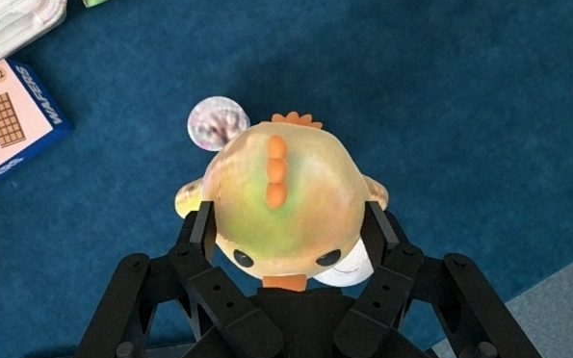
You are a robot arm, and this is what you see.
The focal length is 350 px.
Q1. Is it the case that the yellow toy chick at 292,163 is closer to the camera than the spot at pixel 247,340?
(A) Yes (B) No
A1. (B)

Q2. Tell me the distance between the camera and the spot at pixel 333,190.
(A) 31.8 cm (B) 15.9 cm
A2. (B)

Q3. What's the camera's distance to the spot at pixel 518,326?
(A) 7.9 cm (B) 17.7 cm (C) 11.8 cm
A3. (C)

Q4. Quick one: depth of the spot at pixel 116,343?
(A) 15.7 cm (B) 10.6 cm
A4. (B)

Q5. What's the depth of the spot at pixel 281,338 in this frame?
(A) 1.1 cm (B) 4.8 cm (C) 10.2 cm (D) 2.3 cm
A5. (C)

Q6. From this vantage point, how far off is the spot at pixel 215,308?
(A) 11.3 cm (B) 16.0 cm (C) 7.9 cm
A6. (A)

